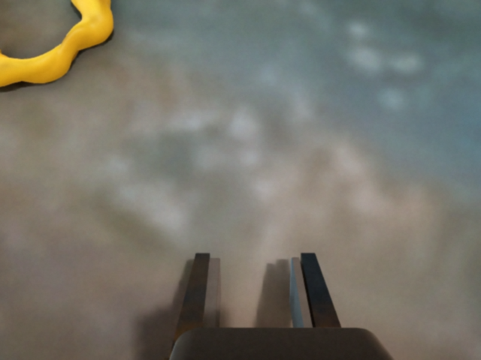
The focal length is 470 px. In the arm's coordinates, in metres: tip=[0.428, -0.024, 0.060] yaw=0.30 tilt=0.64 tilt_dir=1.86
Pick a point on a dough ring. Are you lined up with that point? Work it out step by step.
Dough ring: pixel (92, 35)
Spot straight below the gripper: (252, 276)
Offset right in the picture ≈ -0.057 m
Offset up in the picture ≈ 0.086 m
Picture right, in the arm's axes = (cos(yaw), sin(yaw)) = (cos(0.30), sin(0.30)) = (0.955, 0.296)
Picture up, in the arm's axes = (-sin(yaw), cos(yaw)) = (-0.296, 0.955)
Move = offset right × picture right + offset up × picture up = -0.057 × (0.955, 0.296) + 0.086 × (-0.296, 0.955) = (-0.080, 0.065) m
New position = tip + move = (0.428, -0.024) + (-0.080, 0.065) = (0.348, 0.041) m
Distance to move = √((-0.080)² + 0.065²) = 0.103 m
Lined up (within 0.02 m)? 0.103 ≥ 0.02, so no
